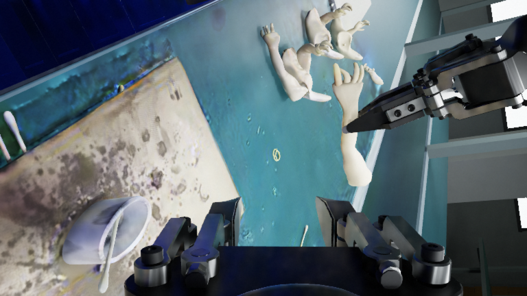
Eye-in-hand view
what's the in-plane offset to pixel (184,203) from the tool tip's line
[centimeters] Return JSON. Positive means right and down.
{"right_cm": -7.0, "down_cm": 3.1}

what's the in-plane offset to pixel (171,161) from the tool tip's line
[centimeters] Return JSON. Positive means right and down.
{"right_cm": -7.9, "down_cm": -0.2}

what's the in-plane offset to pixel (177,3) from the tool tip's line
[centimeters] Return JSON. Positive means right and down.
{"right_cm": -11.4, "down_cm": -15.4}

